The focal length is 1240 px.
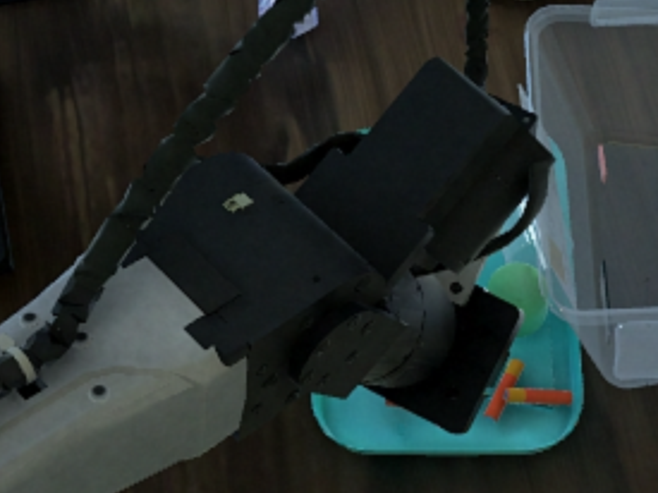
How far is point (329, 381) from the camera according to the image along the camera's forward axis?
1.366 feet

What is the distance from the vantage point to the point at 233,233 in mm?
394

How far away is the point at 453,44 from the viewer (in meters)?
0.929

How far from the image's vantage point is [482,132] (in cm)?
43.3

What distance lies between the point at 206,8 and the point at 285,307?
2.049 feet

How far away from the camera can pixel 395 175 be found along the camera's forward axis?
0.442 m

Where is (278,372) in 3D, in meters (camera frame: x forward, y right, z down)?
(0.396, -0.016, 0.040)

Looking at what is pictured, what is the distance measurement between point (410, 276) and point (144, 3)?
0.544m

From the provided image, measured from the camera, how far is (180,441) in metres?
0.381

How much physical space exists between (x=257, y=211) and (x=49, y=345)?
0.282 feet

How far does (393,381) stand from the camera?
1.729ft

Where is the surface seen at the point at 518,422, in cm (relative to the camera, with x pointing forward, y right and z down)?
(78.2, 12.1, 11.3)

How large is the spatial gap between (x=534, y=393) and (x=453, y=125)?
371 mm

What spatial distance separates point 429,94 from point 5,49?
59.8 cm

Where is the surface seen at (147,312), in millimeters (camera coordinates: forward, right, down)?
(371, -54, 20)

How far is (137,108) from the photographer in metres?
0.926

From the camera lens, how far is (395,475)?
0.776 metres

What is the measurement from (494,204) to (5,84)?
583mm
